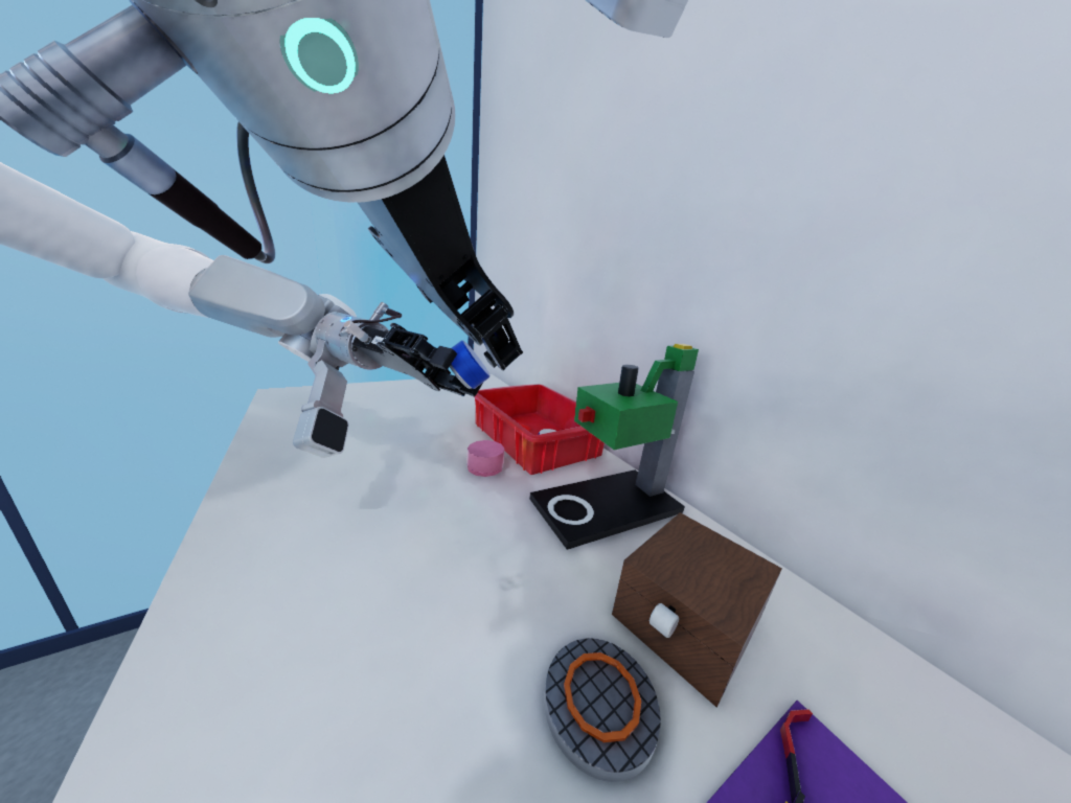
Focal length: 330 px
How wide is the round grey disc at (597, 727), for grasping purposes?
83 mm
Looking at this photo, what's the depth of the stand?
493 mm
